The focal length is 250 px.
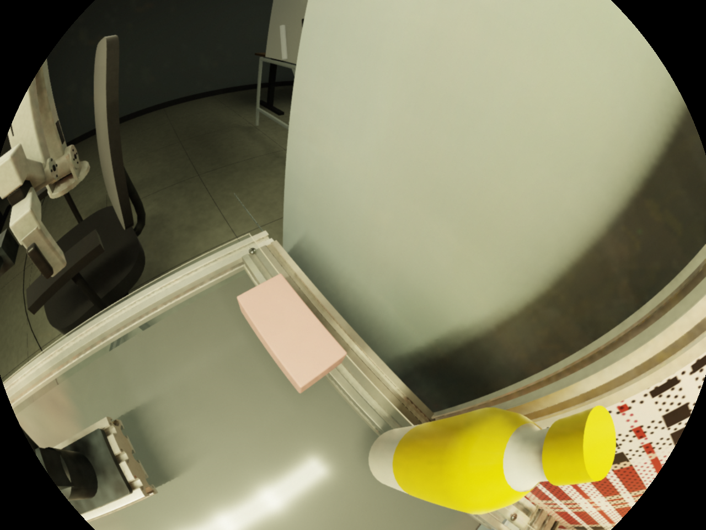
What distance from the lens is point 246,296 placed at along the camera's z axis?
10.17 inches

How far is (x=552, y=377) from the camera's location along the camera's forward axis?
0.398 feet

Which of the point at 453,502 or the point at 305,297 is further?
the point at 305,297

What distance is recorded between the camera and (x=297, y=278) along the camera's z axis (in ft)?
1.130

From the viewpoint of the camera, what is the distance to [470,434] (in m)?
0.098

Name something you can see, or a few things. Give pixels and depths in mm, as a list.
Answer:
- pink box (269, 316): 252 mm

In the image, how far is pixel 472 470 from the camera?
81mm

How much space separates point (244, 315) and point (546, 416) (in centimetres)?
30.4

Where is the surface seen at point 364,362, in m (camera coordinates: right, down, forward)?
(0.014, 0.117, 0.291)

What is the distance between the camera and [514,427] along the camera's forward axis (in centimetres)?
8.6

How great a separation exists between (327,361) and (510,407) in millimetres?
168

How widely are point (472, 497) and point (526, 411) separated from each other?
0.246 feet

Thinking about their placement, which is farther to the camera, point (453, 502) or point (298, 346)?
point (298, 346)

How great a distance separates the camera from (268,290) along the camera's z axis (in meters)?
0.270

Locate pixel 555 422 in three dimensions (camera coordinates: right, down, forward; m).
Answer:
(0.084, 0.065, 0.067)

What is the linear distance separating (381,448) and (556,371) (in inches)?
6.08

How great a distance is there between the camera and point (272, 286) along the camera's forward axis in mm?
274

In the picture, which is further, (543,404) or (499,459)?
(543,404)
